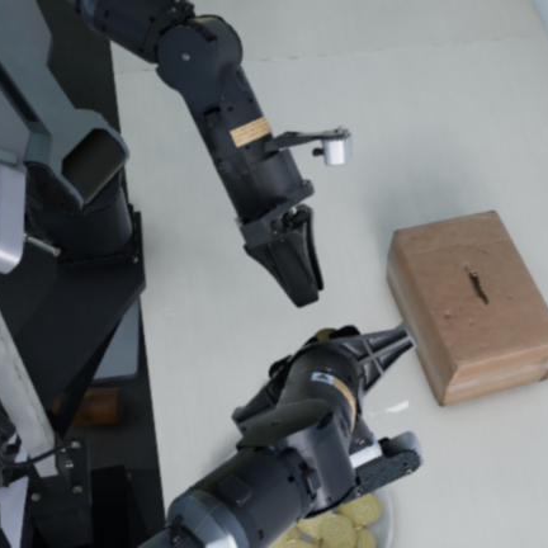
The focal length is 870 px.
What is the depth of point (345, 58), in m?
1.36
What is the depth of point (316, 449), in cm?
54.2
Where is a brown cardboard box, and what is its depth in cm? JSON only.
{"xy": [483, 286], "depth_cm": 100.1}
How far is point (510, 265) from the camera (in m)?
1.02
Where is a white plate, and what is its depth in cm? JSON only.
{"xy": [383, 527], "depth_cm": 92.3}
